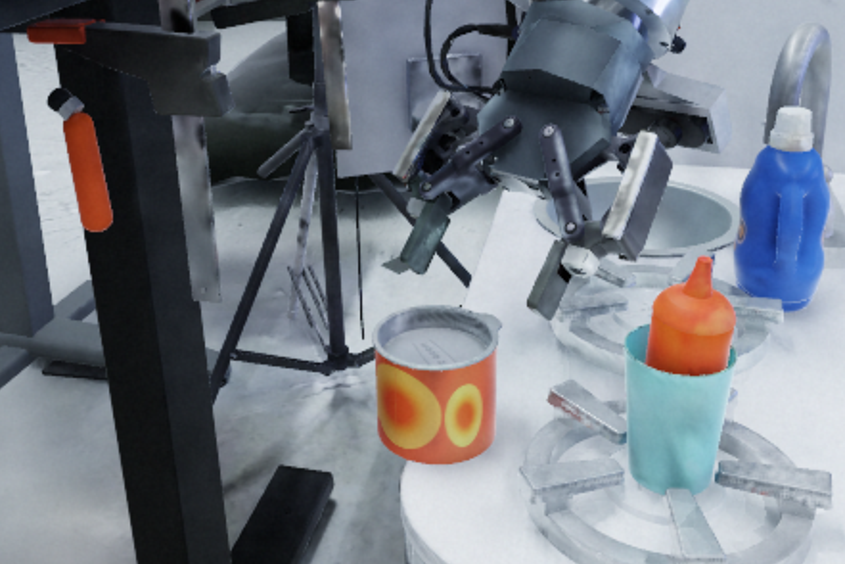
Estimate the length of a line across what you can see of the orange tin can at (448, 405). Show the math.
Physical span ≈ 6.1 cm
Endpoints: (377, 409), (495, 403)
Span in pixels = √((495 - 377)² + (409 - 403)²) = 118 px
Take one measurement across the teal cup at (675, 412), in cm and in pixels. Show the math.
Physical span ≈ 4.3 cm
Endpoints: (626, 402), (724, 423)
Span in pixels = √((724 - 626)² + (423 - 402)²) = 100 px
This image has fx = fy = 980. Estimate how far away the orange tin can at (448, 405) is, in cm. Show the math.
Depth = focal length · physical span / span in pixels = 980 · 6.1 / 118 = 50.7 cm
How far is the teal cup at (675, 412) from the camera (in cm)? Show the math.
Depth = focal length · physical span / span in pixels = 980 · 4.3 / 100 = 42.1 cm
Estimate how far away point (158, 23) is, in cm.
70.4
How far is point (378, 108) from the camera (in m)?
1.118
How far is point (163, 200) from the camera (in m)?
0.724
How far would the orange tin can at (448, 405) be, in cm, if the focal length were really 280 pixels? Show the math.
Depth = focal length · physical span / span in pixels = 280 · 6.1 / 118 = 14.5 cm
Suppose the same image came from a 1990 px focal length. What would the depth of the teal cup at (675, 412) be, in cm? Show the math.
Depth = focal length · physical span / span in pixels = 1990 · 4.3 / 100 = 85.6 cm
